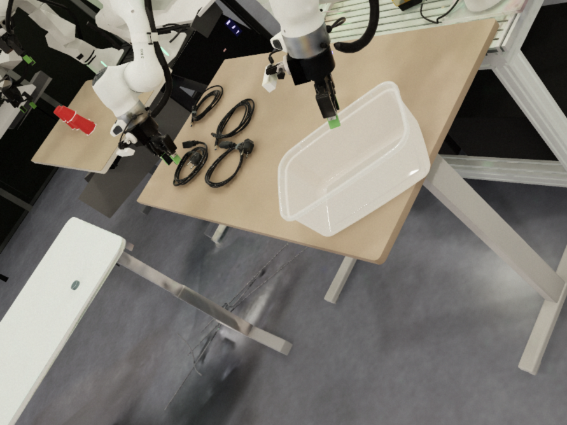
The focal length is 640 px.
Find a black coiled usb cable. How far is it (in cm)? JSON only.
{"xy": [205, 111], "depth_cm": 215.2}
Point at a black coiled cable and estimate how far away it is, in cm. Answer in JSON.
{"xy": [245, 148], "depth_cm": 179.9}
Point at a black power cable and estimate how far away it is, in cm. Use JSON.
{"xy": [198, 161], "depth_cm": 197.6}
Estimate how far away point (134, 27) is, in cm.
184.2
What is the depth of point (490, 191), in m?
2.351
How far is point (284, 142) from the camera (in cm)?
172.2
